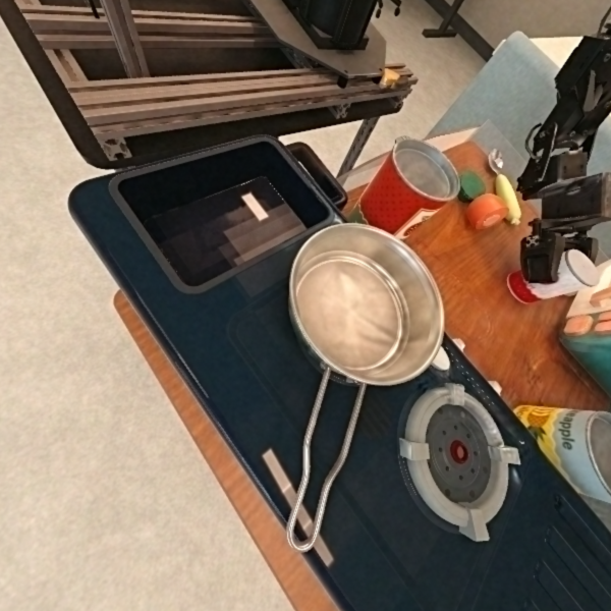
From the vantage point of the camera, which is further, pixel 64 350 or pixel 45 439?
pixel 64 350

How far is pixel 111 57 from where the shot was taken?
245 mm

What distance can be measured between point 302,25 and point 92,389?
985mm

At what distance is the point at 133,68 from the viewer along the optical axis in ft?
0.752

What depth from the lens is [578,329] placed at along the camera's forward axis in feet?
0.865

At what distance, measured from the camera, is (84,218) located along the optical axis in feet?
0.426

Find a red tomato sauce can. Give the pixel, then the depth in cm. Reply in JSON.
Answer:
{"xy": [414, 168], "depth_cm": 18.7}

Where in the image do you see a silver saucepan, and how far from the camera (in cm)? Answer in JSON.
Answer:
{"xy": [335, 312], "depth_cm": 14.7}

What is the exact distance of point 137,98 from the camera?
18.9cm

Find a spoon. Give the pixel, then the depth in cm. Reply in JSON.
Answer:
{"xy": [496, 164], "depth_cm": 37.9}

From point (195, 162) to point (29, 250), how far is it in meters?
1.045

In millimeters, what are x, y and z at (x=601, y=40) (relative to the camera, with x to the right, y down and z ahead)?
(255, -229, 194)

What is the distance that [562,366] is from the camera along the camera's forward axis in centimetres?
27.3

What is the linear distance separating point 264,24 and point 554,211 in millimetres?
426

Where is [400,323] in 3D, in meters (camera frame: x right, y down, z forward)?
(0.069, 0.013, 0.159)

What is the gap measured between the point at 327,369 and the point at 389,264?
95 millimetres

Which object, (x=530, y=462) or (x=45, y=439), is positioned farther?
(x=45, y=439)

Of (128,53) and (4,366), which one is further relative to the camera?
(4,366)

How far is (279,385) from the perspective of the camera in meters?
0.134

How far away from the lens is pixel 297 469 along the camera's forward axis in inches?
4.74
